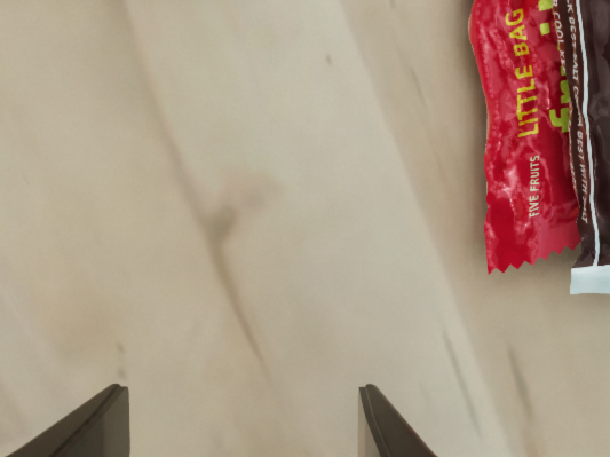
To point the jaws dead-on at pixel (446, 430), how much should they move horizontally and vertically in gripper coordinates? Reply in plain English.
To line the gripper up with pixel (446, 430) in its own frame, it should move 0.043 m to the right and 0.023 m down.
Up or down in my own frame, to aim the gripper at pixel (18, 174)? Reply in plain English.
For pointing at pixel (18, 174), the required vertical shift in the gripper's own frame is up.
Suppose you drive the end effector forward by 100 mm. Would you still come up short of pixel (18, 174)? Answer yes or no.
no
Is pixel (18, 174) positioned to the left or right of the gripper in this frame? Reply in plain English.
To line up with pixel (18, 174), the gripper must shift left.
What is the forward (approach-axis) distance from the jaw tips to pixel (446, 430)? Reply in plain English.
The remaining forward travel before the fingers are even with pixel (446, 430) is 0.055 m.
